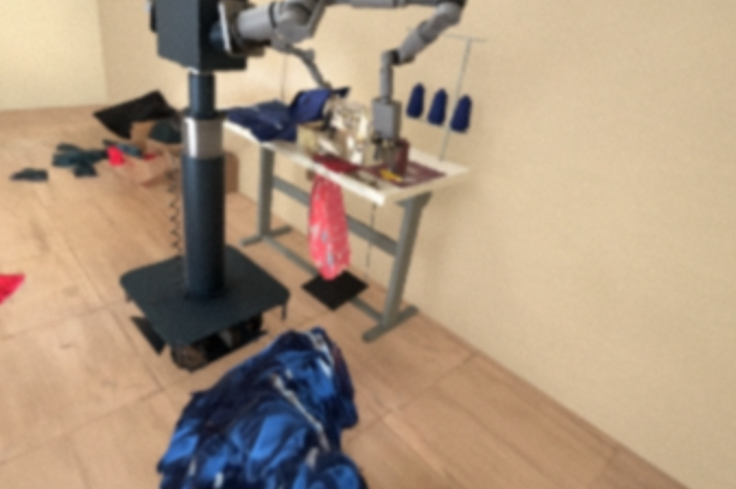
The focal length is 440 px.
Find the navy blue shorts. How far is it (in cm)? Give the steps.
Location: (309, 108)
Opposite edges: (253, 137), (345, 87)
Size in the image = sqrt((345 - 253)^2 + (137 - 87)^2) = 105 px
Physical size: about 42.4 cm
Distance = focal length * physical size / size in the image = 440 * 42.4 / 105 = 177.7 cm
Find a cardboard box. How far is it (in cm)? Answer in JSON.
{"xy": [129, 173], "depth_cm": 310.4}
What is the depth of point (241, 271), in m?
1.910
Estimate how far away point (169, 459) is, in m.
1.370
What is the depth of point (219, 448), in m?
1.347
